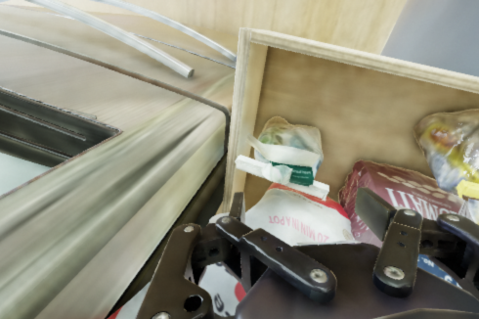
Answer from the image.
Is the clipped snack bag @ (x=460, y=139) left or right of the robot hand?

Right, that's it.

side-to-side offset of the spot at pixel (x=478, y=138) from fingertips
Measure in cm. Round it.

From here, 18 cm to the right.

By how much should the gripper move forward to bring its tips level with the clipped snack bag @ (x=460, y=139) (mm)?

Still 56 mm.

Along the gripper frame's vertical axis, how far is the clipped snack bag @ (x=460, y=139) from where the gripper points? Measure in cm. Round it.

In the tool frame, the vertical correction needed to align with the clipped snack bag @ (x=460, y=139) is 3 cm up.

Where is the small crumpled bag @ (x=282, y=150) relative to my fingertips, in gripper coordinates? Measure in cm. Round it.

It's 1 cm to the left, 3 cm up and 4 cm forward in the gripper's frame.

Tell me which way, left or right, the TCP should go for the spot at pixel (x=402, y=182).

Confirmed: right.

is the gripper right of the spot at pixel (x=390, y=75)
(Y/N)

N

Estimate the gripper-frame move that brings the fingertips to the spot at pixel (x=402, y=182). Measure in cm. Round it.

In the end effector's own frame, reaching the spot at pixel (x=402, y=182) takes a move of 14 cm to the right, 2 cm down and 7 cm forward.

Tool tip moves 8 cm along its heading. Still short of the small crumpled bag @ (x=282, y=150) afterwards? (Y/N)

N

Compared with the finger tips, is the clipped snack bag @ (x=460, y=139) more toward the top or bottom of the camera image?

The clipped snack bag @ (x=460, y=139) is nearer the top of the camera image than the finger tips.

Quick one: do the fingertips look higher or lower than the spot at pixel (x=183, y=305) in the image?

In the image, the fingertips appear higher than the spot at pixel (x=183, y=305).

